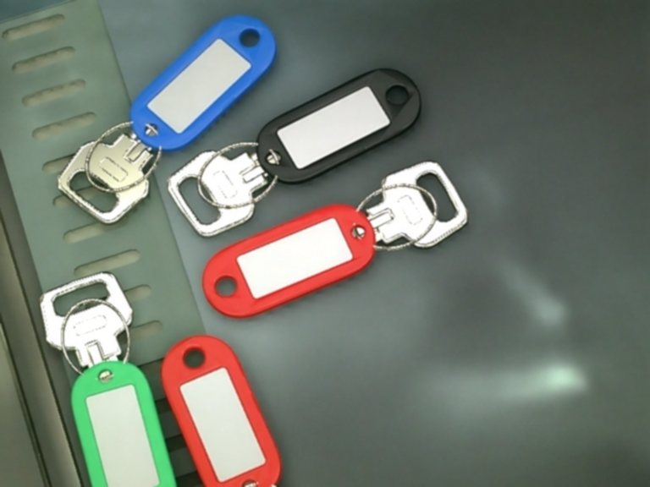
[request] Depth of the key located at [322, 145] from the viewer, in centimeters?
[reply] 61.5
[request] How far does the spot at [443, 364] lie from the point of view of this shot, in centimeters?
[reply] 59.2
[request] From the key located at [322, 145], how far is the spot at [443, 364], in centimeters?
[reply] 7.2
